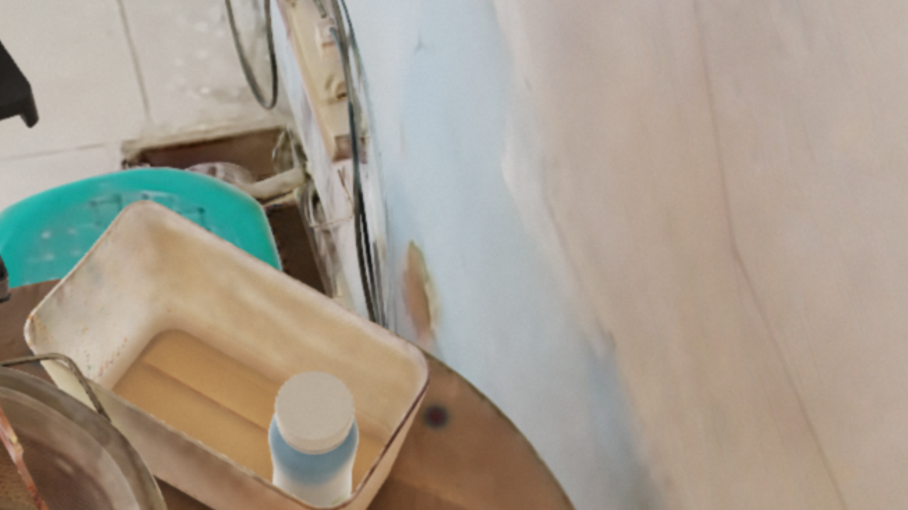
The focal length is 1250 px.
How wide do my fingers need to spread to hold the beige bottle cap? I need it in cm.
A grasp on the beige bottle cap requires a jaw opening of about 4.0 cm.
